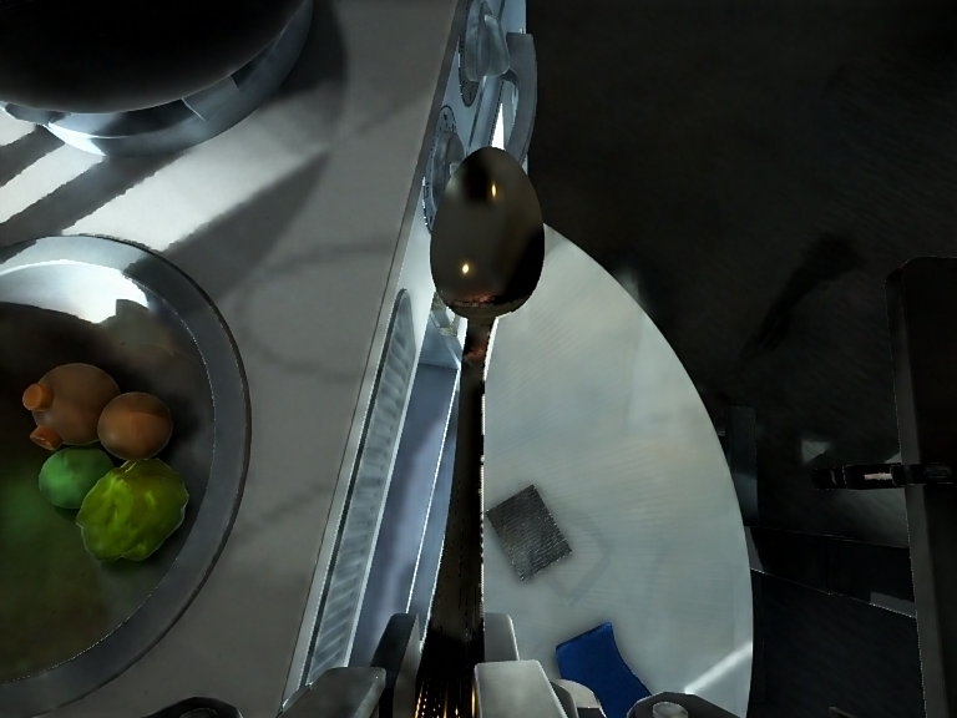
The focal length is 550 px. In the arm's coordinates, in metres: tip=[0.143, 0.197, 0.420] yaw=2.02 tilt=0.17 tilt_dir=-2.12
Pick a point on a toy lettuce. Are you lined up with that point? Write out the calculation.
Toy lettuce: at (137, 512)
Spot straight below the gripper: (514, 532)
Gap right in the picture ≈ -0.136 m
Gap up in the picture ≈ 0.030 m
Picture right, in the arm's axes = (cos(yaw), sin(yaw)) = (cos(2.02), sin(2.02)) = (-0.434, 0.901)
Picture up, in the arm's axes = (-sin(yaw), cos(yaw)) = (-0.901, -0.434)
Move = gap right · picture right + gap up · picture up = -0.136 · (-0.434, 0.901) + 0.030 · (-0.901, -0.434) = (0.032, -0.136) m
Goal = tip + move = (0.143, 0.197) + (0.032, -0.136) = (0.175, 0.061) m
Distance to move = √(0.032² + (-0.136)²) = 0.140 m
Lined up (within 0.02 m)? 0.140 ≥ 0.02, so no
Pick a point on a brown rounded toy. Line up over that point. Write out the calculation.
Brown rounded toy: at (60, 393)
Spot straight below the gripper: (514, 532)
Gap right in the picture ≈ -0.171 m
Gap up in the picture ≈ 0.077 m
Picture right, in the arm's axes = (cos(yaw), sin(yaw)) = (cos(2.02), sin(2.02)) = (-0.434, 0.901)
Picture up, in the arm's axes = (-sin(yaw), cos(yaw)) = (-0.901, -0.434)
Move = gap right · picture right + gap up · picture up = -0.171 · (-0.434, 0.901) + 0.077 · (-0.901, -0.434) = (0.005, -0.187) m
Goal = tip + move = (0.143, 0.197) + (0.005, -0.187) = (0.148, 0.010) m
Distance to move = √(0.005² + (-0.187)²) = 0.187 m
Lined up before the move (within 0.02 m)? 0.187 ≥ 0.02, so no
